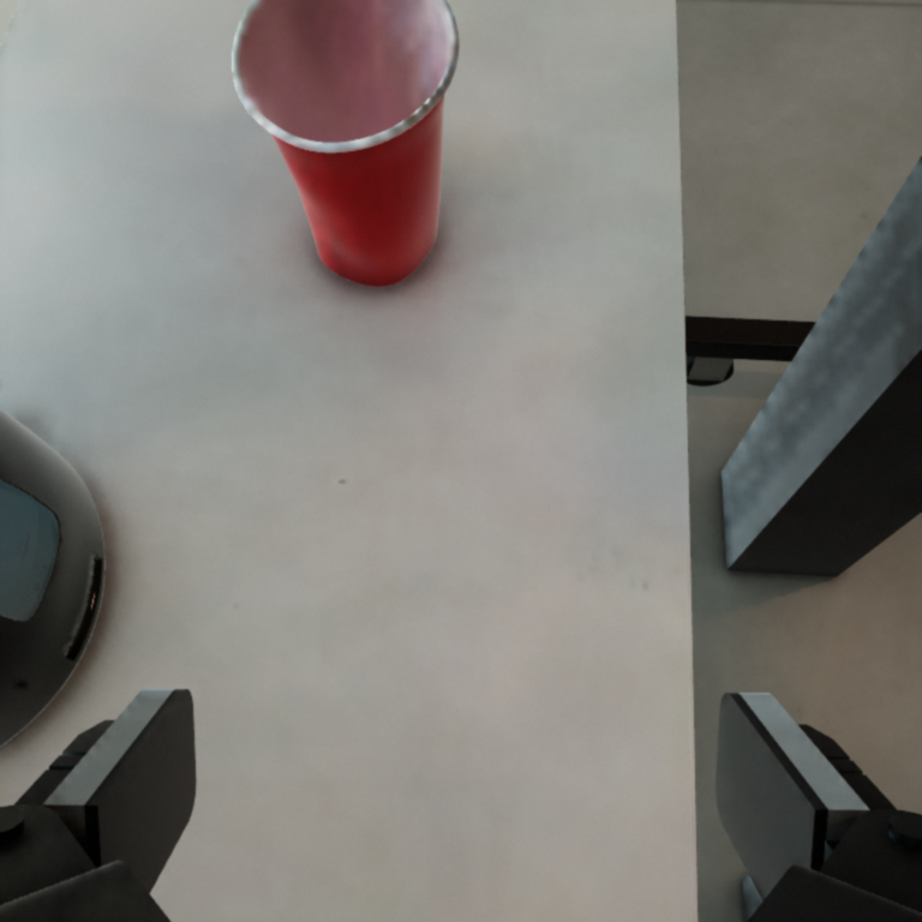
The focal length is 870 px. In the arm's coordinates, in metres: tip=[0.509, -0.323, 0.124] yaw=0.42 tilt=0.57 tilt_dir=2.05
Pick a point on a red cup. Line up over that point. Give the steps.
Red cup: at (373, 147)
Spot straight below the gripper: (473, 796)
Error right in the picture ≈ -0.038 m
Error up in the picture ≈ 0.233 m
Picture right, in the arm's axes = (cos(yaw), sin(yaw)) = (cos(0.42), sin(0.42)) = (0.913, 0.408)
Picture up, in the arm's axes = (-sin(yaw), cos(yaw)) = (-0.408, 0.913)
Move = error right × picture right + error up × picture up = -0.038 × (0.913, 0.408) + 0.233 × (-0.408, 0.913) = (-0.130, 0.197) m
Goal = tip + move = (0.509, -0.323) + (-0.130, 0.197) = (0.379, -0.126) m
Distance to move = √((-0.130)² + 0.197²) = 0.236 m
Lined up already (within 0.02 m)? 0.236 ≥ 0.02, so no
